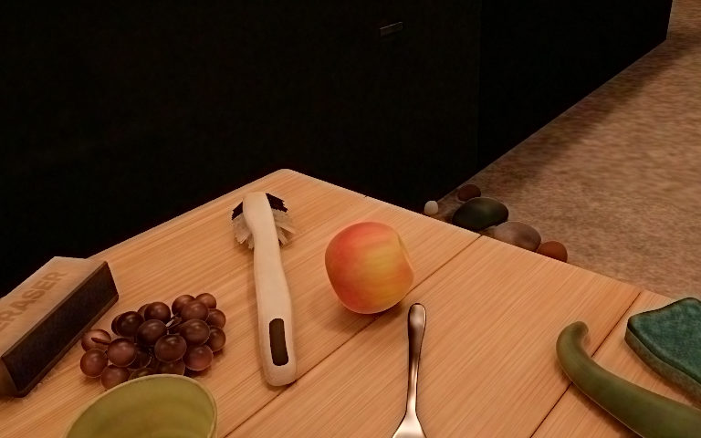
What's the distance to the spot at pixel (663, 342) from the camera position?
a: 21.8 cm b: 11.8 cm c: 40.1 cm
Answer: c
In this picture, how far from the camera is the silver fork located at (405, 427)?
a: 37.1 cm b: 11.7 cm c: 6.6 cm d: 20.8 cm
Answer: a
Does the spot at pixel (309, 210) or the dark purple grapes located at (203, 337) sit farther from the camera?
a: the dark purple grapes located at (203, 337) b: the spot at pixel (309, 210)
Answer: b
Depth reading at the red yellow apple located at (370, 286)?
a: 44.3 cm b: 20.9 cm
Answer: a
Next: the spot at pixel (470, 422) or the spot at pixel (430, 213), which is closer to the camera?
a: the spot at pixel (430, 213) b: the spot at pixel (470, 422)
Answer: b
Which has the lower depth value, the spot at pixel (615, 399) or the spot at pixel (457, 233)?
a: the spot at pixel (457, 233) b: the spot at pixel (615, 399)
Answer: b
